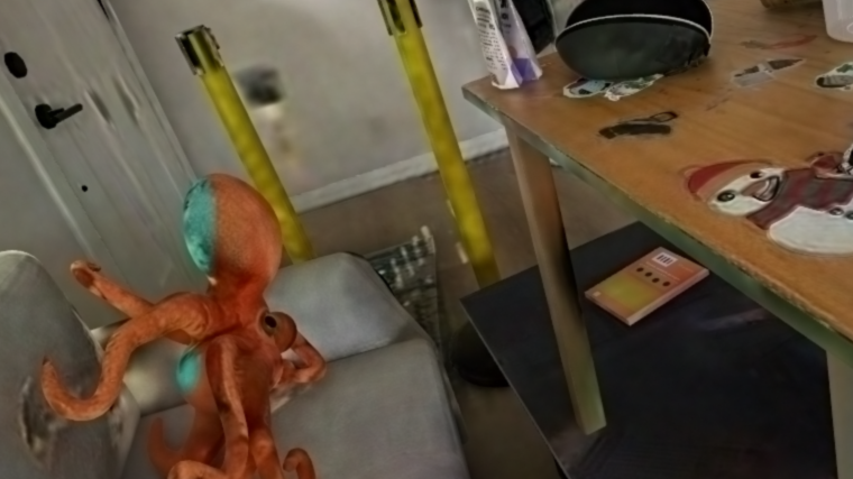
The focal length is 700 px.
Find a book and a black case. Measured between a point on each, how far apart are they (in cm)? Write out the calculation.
Book: pixel (635, 298), depth ≈ 124.9 cm
Black case: pixel (658, 20), depth ≈ 66.8 cm
Gap across the image ≈ 36.6 cm
Depth gap = 124.9 - 66.8 = 58.1 cm
Straight-line distance = √(gap across the image² + depth gap²) = √(36.6² + 58.1²) = 68.7 cm
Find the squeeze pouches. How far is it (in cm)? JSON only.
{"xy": [504, 2], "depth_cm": 75.5}
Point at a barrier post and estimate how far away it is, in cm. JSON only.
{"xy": [413, 52], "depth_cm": 154.8}
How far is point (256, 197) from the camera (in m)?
1.211
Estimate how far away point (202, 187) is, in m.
1.180
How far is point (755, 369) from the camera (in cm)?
104.3
